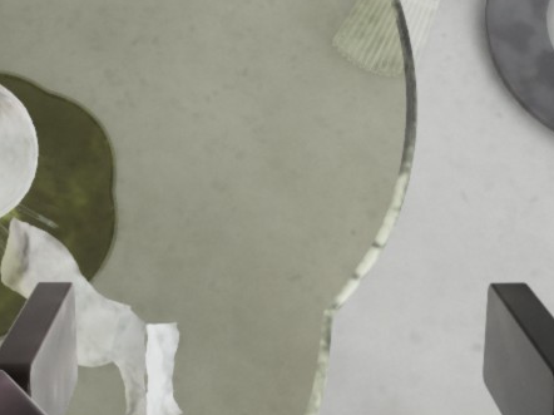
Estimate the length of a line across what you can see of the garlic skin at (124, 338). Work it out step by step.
Actual span ~ 6.0 cm
Endpoints: (45, 230), (179, 414)
Span in pixels = sqrt((179 - 45)**2 + (414 - 230)**2) = 228 px
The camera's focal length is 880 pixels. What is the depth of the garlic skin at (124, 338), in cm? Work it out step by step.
Depth = focal length * actual span / span in pixels = 880 * 6.0 / 228 = 23.2 cm
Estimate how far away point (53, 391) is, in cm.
15.6
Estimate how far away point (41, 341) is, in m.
0.144
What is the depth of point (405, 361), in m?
0.345
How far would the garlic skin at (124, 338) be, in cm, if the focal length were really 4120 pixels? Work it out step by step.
Depth = focal length * actual span / span in pixels = 4120 * 6.0 / 228 = 108.4 cm
